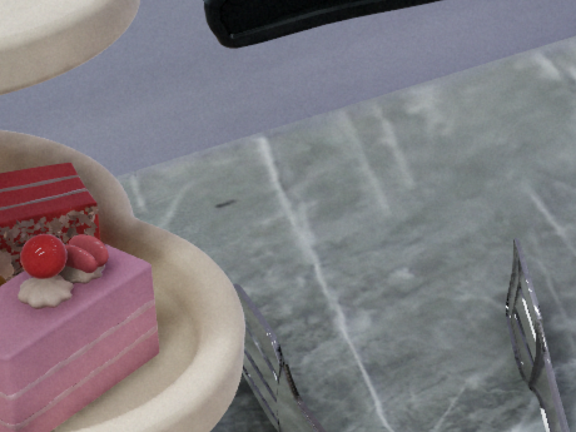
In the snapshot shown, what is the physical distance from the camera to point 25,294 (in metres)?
0.58

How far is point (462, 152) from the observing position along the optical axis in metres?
0.96

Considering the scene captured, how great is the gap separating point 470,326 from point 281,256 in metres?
0.10

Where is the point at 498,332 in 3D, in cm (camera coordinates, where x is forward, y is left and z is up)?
(84.6, -8.9, -4.9)

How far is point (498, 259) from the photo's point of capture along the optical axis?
2.919ft

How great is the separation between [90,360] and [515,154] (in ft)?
1.36

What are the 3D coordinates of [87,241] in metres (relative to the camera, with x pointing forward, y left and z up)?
(0.594, 0.059, -0.007)

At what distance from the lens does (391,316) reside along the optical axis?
0.86m

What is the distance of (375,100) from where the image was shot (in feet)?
3.30

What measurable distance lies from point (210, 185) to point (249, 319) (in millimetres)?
163

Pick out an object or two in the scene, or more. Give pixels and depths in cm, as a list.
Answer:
- pink cake slice (53, 311): 58.0 cm

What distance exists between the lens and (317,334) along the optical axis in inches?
33.34

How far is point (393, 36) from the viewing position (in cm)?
105.1

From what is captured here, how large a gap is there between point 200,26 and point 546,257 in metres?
0.21

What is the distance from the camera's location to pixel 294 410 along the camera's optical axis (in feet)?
2.50
